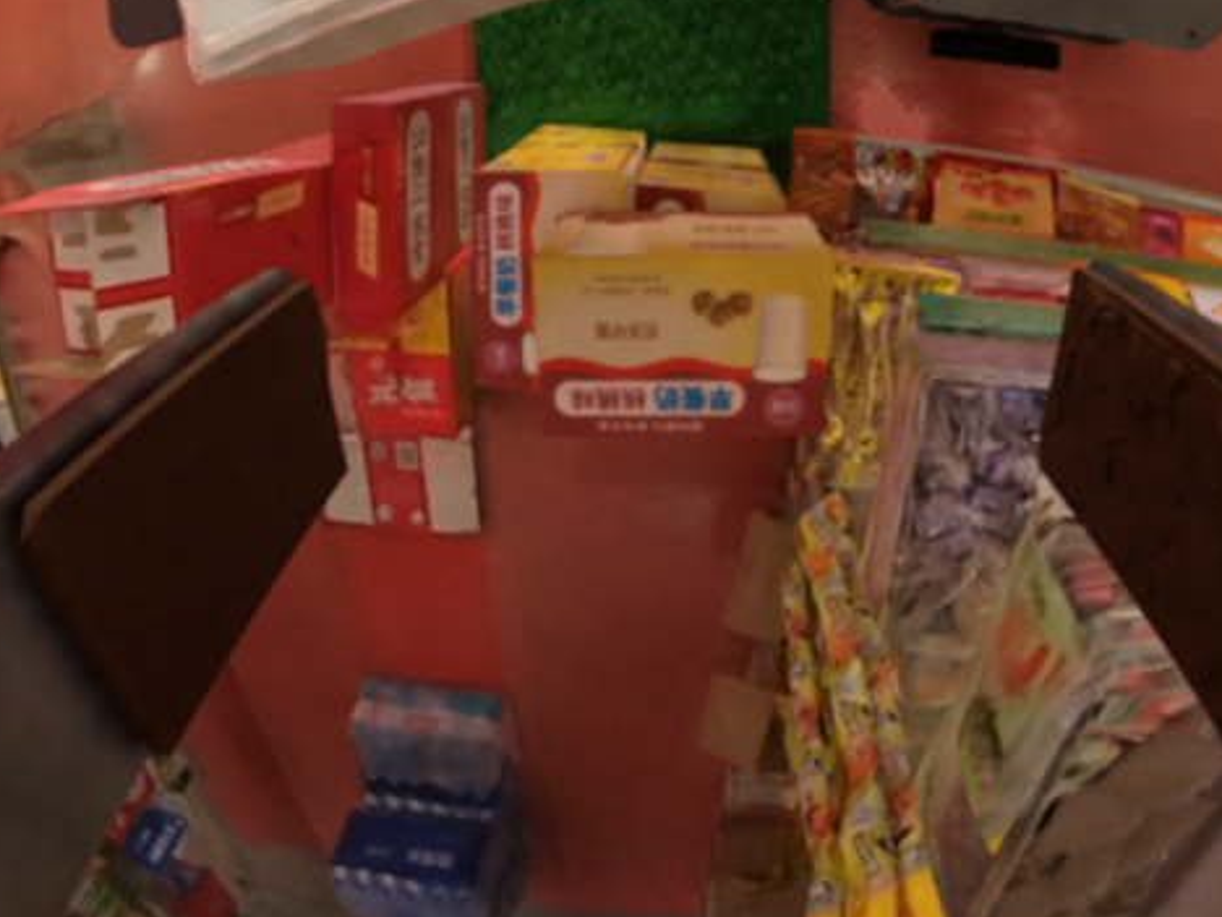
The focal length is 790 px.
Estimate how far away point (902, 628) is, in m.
0.565
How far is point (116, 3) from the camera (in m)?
0.458
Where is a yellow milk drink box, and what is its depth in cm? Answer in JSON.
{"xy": [727, 353], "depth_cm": 71.0}
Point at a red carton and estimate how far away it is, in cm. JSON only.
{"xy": [374, 212], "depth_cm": 85.4}
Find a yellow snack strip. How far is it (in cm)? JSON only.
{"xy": [808, 698], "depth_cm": 67.1}
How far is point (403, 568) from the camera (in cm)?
159.1
